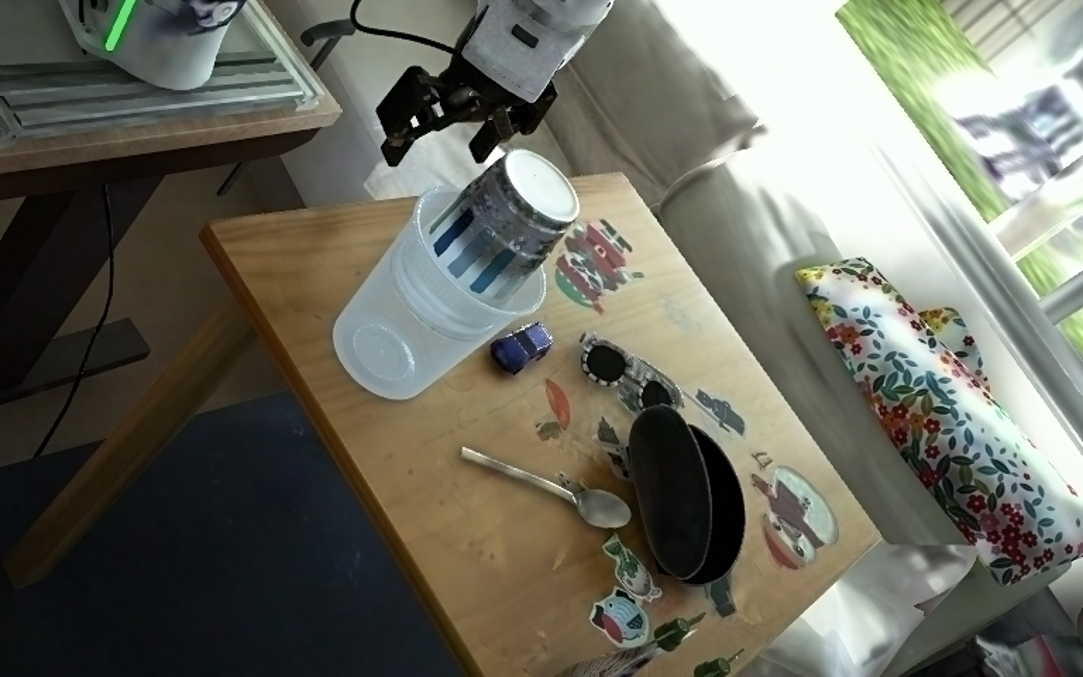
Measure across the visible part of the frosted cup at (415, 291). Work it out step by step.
Real size ≈ 9.5 cm
Edge pixels: (381, 258), (476, 349)
Size in the image = sqrt((476 - 381)^2 + (349 - 258)^2) = 132 px
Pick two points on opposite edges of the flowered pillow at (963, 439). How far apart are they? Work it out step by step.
Real size ≈ 69.6 cm
Edge pixels: (831, 263), (1058, 566)
Size in the image = sqrt((1058 - 831)^2 + (566 - 263)^2) = 379 px
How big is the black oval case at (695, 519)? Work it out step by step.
Real size ≈ 15.7 cm
Edge pixels: (667, 404), (712, 583)
Size in the image = sqrt((712 - 667)^2 + (583 - 404)^2) = 185 px
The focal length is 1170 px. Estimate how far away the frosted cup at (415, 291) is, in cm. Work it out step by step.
Distance from the camera = focal length * real size / size in the image = 1170 * 9.5 / 132 = 84.2 cm
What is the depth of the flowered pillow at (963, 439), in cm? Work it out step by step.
Distance from the camera = focal length * real size / size in the image = 1170 * 69.6 / 379 = 214.9 cm
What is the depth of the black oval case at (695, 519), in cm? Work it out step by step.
Distance from the camera = focal length * real size / size in the image = 1170 * 15.7 / 185 = 99.3 cm
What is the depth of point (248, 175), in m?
2.404
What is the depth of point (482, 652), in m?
0.808
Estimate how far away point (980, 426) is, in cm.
213.3
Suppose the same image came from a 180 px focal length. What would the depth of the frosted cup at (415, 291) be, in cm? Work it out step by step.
Distance from the camera = focal length * real size / size in the image = 180 * 9.5 / 132 = 13.0 cm
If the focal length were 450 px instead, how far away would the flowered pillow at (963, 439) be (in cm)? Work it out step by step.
Distance from the camera = focal length * real size / size in the image = 450 * 69.6 / 379 = 82.6 cm
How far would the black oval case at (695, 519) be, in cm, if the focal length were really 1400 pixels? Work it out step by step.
Distance from the camera = focal length * real size / size in the image = 1400 * 15.7 / 185 = 118.8 cm
